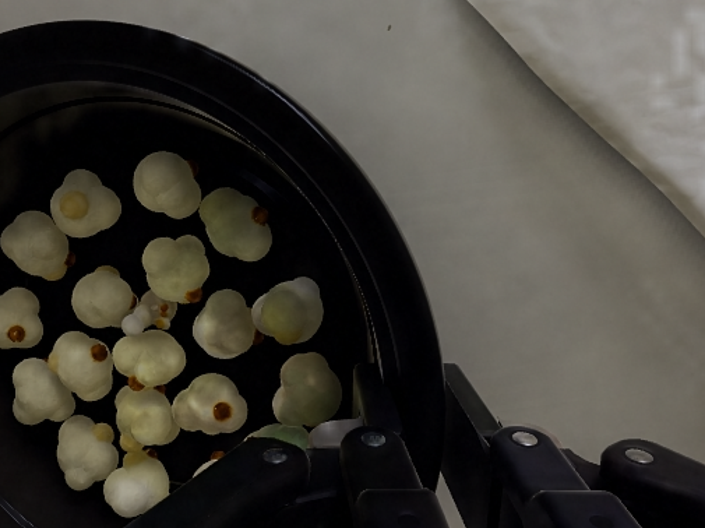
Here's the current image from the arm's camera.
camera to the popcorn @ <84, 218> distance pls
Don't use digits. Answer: nineteen centimetres
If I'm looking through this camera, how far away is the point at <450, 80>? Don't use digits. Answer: twenty centimetres
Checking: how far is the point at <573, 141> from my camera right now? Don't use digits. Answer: twenty centimetres
